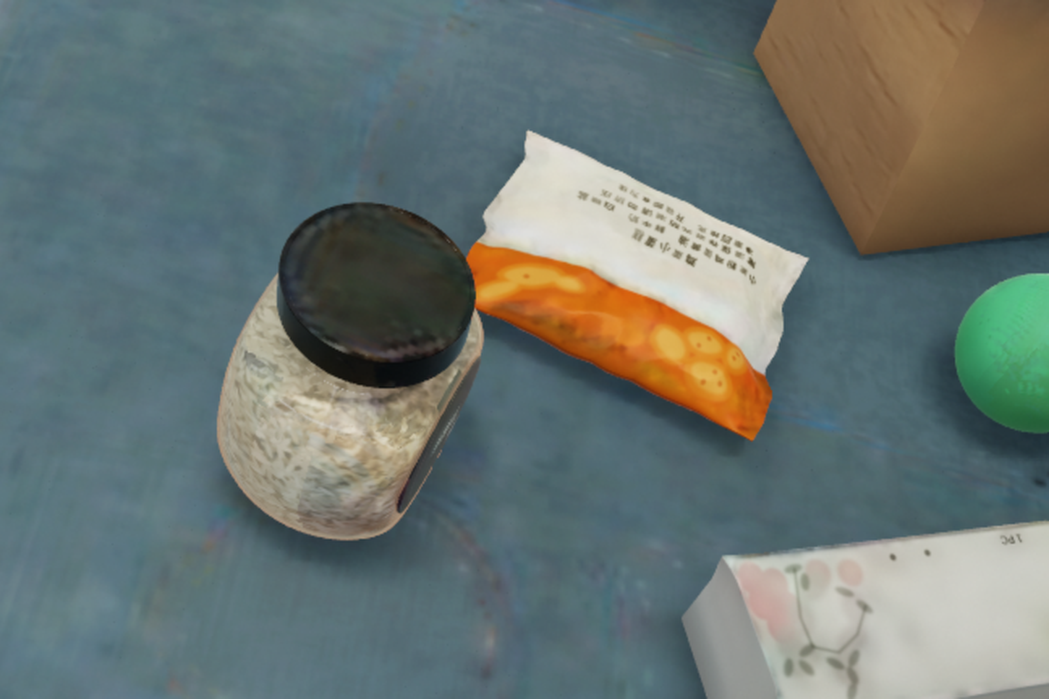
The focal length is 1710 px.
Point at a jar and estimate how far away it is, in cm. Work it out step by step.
Location: (280, 445)
Edge pixels: (221, 392), (451, 431)
Size in pixels = sqrt((451 - 221)^2 + (431 - 392)^2) = 233 px
Physical size ≈ 7.9 cm
Depth = focal length * physical size / size in pixels = 1710 * 7.9 / 233 = 58.0 cm
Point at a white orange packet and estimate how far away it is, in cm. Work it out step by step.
Location: (583, 251)
Edge pixels: (484, 212), (776, 348)
Size in pixels = sqrt((776 - 484)^2 + (348 - 212)^2) = 322 px
Physical size ≈ 12.8 cm
Depth = focal length * physical size / size in pixels = 1710 * 12.8 / 322 = 68.0 cm
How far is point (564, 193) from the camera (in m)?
0.688
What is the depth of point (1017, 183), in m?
0.716
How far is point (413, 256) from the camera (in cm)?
54.9
